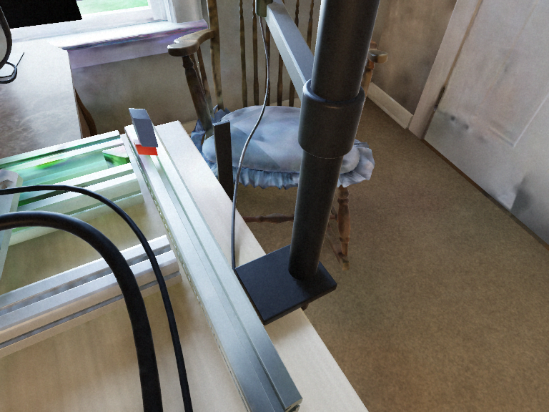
In camera coordinates, the wooden chair seen at x=198, y=89 has a depth of 908 millimeters.
The z-distance from the camera to point x=59, y=59 is 1043 millimeters.
The camera's distance to point x=337, y=335 comes out to 1065 millimeters.
Straight-line distance, point x=359, y=351 to the wooden chair seen at x=198, y=89: 854 millimeters.
Point x=359, y=351 sits 1035 millimeters from the camera.
